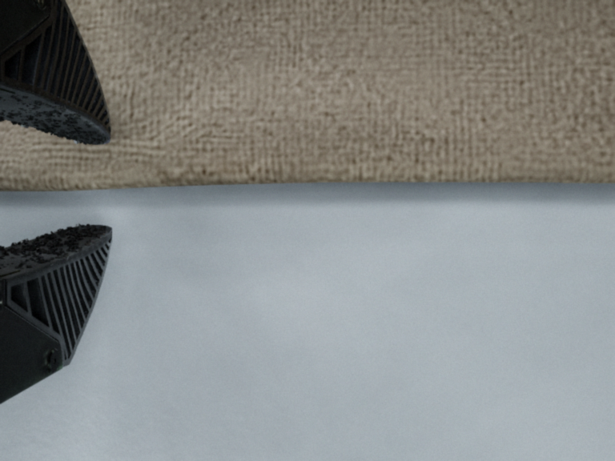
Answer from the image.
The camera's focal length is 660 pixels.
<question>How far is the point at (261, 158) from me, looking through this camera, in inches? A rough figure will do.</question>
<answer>8 in from the camera.</answer>
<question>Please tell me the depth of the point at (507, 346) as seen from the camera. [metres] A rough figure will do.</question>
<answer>0.19 m.</answer>
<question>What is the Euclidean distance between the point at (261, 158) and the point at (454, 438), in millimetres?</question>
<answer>Close to 99 mm.</answer>
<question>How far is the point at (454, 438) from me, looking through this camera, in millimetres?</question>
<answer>Close to 191 mm.</answer>
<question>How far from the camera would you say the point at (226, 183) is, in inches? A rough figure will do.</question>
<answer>About 8 in.</answer>
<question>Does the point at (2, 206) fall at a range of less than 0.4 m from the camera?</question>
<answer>yes</answer>
